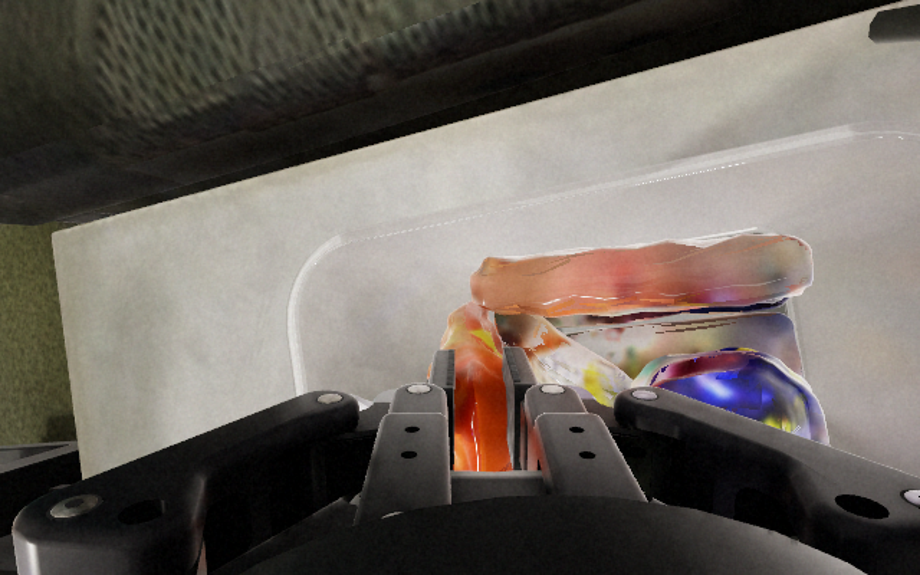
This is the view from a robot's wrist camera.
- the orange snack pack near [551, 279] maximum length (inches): 4.4
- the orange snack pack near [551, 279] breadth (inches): 1.0
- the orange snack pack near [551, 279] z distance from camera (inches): 7.8
